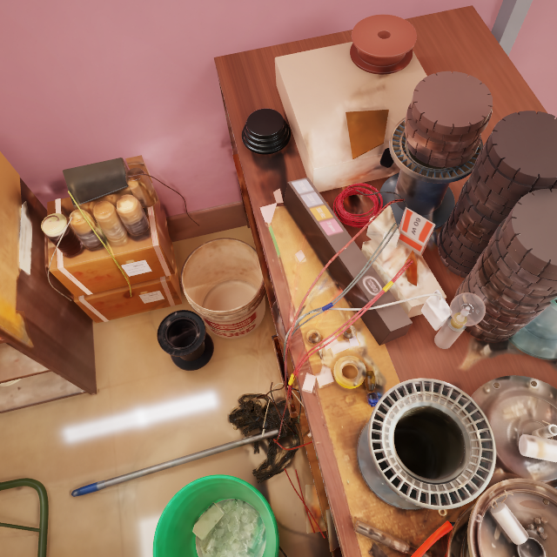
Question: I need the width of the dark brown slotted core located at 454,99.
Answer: 12.5 cm

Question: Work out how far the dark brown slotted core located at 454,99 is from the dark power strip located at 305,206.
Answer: 32.5 cm

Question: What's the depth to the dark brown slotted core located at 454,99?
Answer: 76.5 cm

